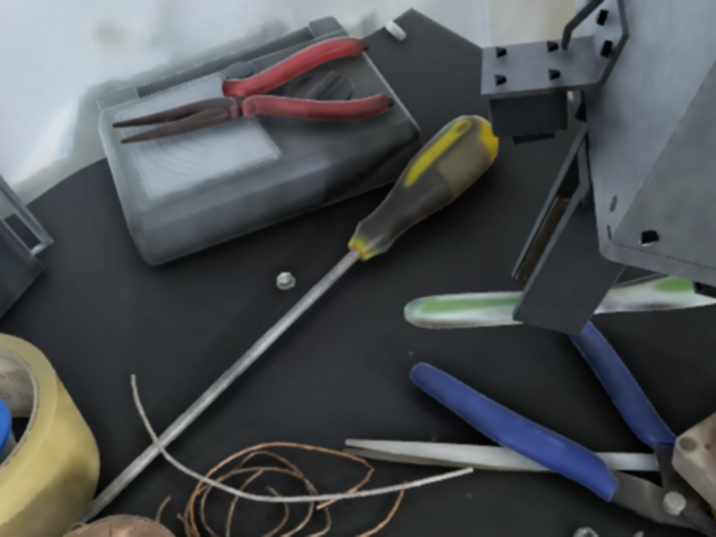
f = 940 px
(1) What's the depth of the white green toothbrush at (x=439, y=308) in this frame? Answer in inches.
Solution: 14.5 in
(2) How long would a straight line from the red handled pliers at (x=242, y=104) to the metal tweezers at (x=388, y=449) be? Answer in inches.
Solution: 8.6 in
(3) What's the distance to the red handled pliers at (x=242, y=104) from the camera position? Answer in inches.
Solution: 19.9 in
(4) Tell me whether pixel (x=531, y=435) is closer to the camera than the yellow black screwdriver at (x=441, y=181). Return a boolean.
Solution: true
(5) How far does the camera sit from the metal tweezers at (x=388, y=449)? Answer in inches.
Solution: 15.0 in
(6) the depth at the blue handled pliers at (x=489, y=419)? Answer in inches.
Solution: 14.9 in
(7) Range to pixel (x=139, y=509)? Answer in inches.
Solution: 15.2 in
